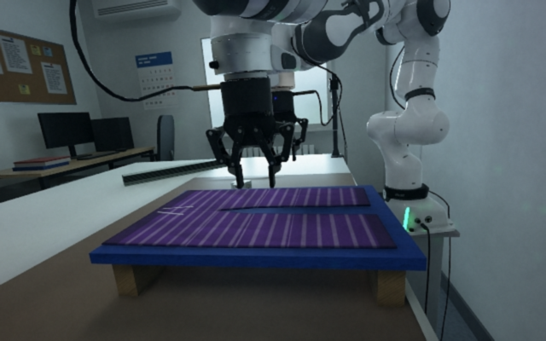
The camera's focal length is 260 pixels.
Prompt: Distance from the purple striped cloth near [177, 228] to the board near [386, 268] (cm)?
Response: Around 37.4 cm.

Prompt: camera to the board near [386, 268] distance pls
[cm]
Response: Around 37.6 cm.

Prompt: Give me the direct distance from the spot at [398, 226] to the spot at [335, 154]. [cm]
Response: Around 124.6 cm.

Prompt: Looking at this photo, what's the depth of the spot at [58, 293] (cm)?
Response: Around 50.9 cm.

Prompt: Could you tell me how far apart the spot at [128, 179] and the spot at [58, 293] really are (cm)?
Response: Around 90.5 cm.

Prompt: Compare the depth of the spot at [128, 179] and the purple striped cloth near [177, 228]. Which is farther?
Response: The spot at [128, 179].

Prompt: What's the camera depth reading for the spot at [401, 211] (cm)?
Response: Around 85.7 cm.

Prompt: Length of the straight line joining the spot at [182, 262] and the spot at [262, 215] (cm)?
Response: Around 18.2 cm.

